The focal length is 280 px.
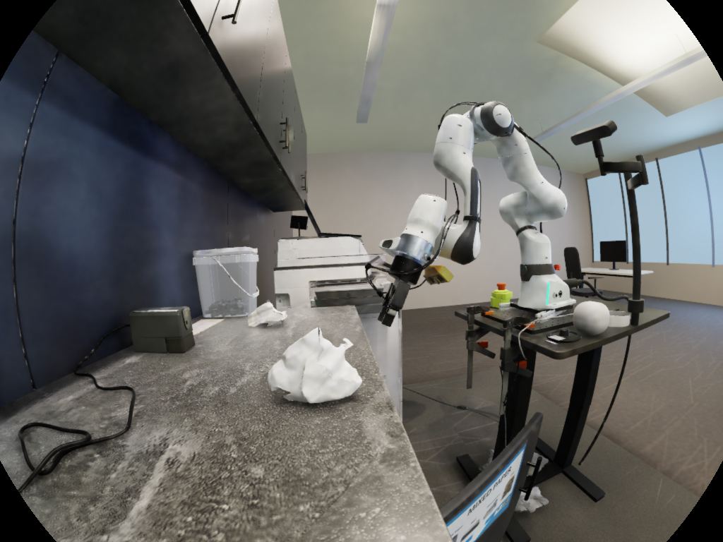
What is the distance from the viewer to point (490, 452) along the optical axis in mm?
1094

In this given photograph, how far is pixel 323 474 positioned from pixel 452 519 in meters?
0.27

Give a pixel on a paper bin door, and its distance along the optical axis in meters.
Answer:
[488,496], 0.363 meters

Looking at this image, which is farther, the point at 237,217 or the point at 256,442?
the point at 237,217

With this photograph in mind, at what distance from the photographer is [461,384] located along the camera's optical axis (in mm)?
2037

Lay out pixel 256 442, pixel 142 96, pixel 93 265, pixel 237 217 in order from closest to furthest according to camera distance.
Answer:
pixel 256 442
pixel 93 265
pixel 142 96
pixel 237 217

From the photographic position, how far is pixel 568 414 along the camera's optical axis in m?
0.90

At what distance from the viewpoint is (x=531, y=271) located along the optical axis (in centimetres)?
79.0

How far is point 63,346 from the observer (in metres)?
0.32

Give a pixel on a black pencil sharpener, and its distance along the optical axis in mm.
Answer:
[150,332], 511 mm

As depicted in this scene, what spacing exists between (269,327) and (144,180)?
1.938 ft

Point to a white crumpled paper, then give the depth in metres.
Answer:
(258, 316), 0.814 metres

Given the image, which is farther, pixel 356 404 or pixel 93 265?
pixel 93 265

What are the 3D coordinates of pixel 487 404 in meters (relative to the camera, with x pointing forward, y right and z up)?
(1.657, 0.870, -0.923)

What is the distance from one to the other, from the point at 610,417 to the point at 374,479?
1932 mm

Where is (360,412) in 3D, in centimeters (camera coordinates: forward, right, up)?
(32.3, -0.1, -17.8)

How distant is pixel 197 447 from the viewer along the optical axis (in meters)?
0.23

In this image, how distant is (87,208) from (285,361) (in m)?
0.57

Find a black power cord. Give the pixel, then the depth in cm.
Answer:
(105, 439), 18.5 cm

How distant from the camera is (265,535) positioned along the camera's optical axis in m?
0.13

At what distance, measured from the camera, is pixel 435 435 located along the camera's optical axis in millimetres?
1411

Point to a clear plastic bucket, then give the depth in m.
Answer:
[228, 271], 0.926 m
